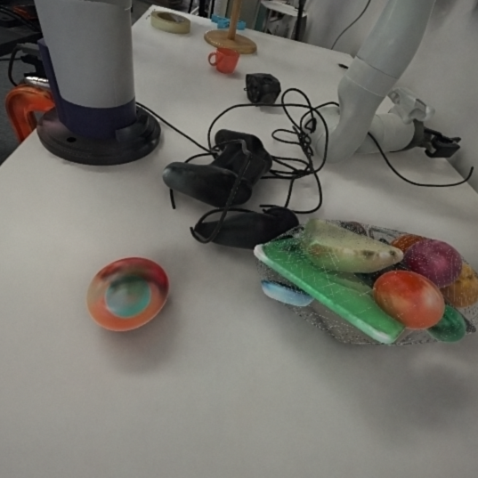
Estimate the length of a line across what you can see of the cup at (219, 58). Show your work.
Physical size ~ 6.8 cm
Opposite edges: (208, 55), (236, 64)
Size in pixels = sqrt((236 - 208)**2 + (64 - 55)**2) = 29 px
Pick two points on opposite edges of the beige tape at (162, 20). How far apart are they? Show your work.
Physical size ~ 11.3 cm
Opposite edges: (150, 18), (190, 26)
Size in pixels = sqrt((190 - 150)**2 + (26 - 18)**2) = 41 px
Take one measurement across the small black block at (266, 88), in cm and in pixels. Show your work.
Physical size ~ 7.4 cm
Opposite edges: (245, 87), (281, 89)
Size in pixels = sqrt((281 - 245)**2 + (89 - 87)**2) = 36 px
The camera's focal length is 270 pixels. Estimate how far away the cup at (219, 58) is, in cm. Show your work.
Distance from the camera = focal length * physical size / size in pixels = 270 * 6.8 / 29 = 63.3 cm
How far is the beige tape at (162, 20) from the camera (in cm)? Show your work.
Distance from the camera = focal length * physical size / size in pixels = 270 * 11.3 / 41 = 74.4 cm
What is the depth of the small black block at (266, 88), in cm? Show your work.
Distance from the camera = focal length * physical size / size in pixels = 270 * 7.4 / 36 = 55.5 cm
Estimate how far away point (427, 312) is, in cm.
19.3
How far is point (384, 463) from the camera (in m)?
0.202
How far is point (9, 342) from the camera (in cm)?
20.4
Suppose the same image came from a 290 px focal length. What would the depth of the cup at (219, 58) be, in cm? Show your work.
Distance from the camera = focal length * physical size / size in pixels = 290 * 6.8 / 29 = 68.0 cm
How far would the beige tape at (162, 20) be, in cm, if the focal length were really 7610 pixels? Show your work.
Distance from the camera = focal length * physical size / size in pixels = 7610 * 11.3 / 41 = 2097.4 cm
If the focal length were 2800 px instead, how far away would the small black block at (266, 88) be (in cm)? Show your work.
Distance from the camera = focal length * physical size / size in pixels = 2800 * 7.4 / 36 = 575.6 cm
